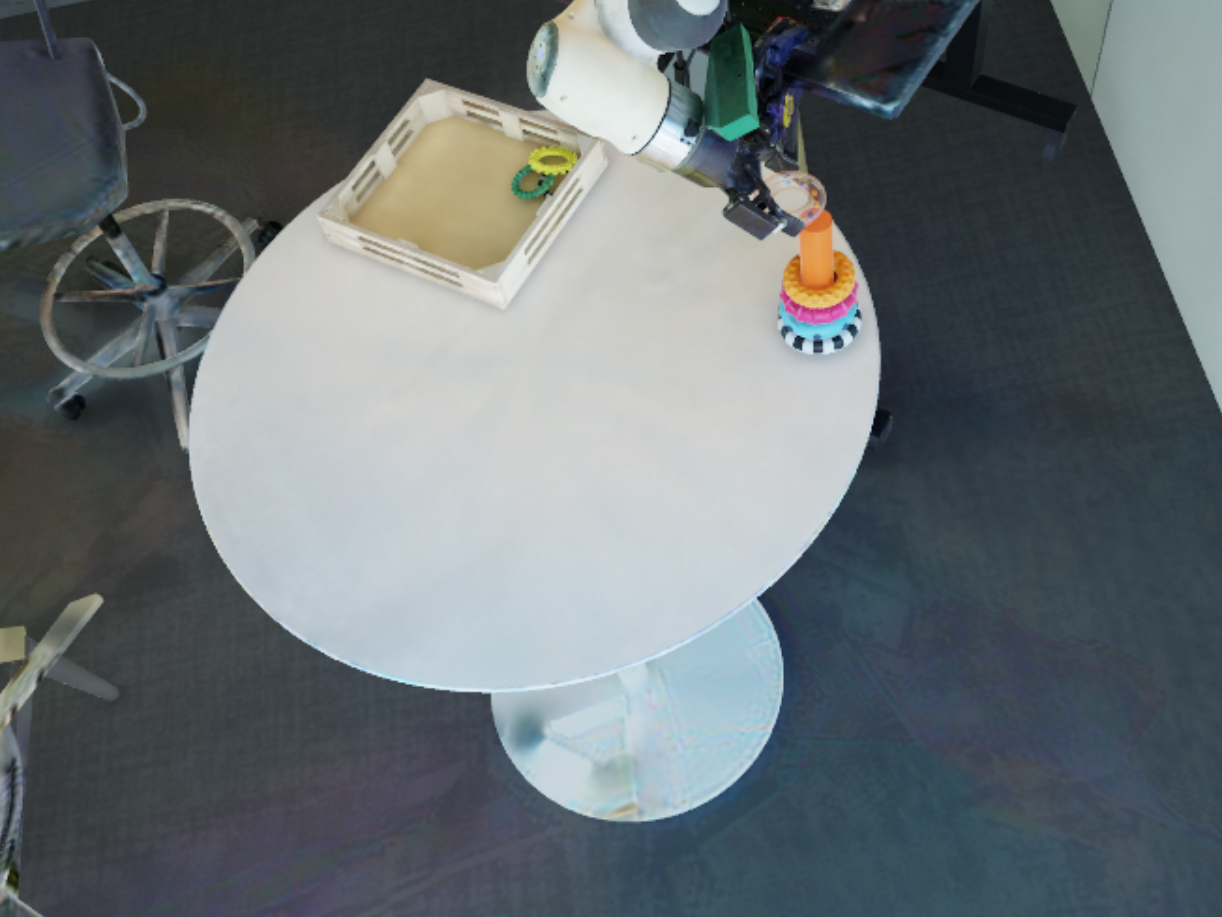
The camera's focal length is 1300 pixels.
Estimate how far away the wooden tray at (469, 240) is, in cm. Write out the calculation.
Actual size: about 30.9 cm
Edge pixels: (367, 151), (562, 227)
Size in the image = sqrt((562 - 367)^2 + (227 - 151)^2) = 209 px
Distance = focal length * actual size / size in the image = 1300 * 30.9 / 209 = 192.2 cm
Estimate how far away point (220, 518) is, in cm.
166.8
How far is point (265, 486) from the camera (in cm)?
168.2
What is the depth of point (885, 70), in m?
1.848
